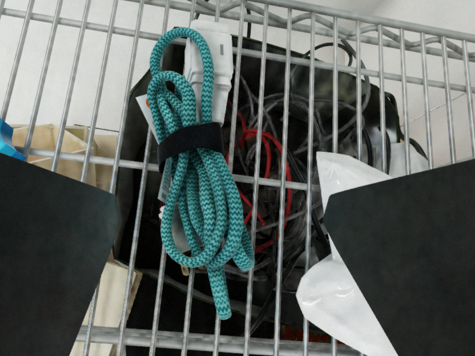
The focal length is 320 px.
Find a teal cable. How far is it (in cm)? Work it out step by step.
Location: (177, 142)
Opposite edges: (179, 27), (204, 268)
Span in pixels = √((204 − 179)² + (268 − 27)²) = 242 px
Actual span ≈ 14.2 cm
Distance from the camera = focal length × actual span / span in pixels = 320 × 14.2 / 242 = 18.8 cm
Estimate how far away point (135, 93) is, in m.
0.318
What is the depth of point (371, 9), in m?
0.966
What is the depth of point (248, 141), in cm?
44.8
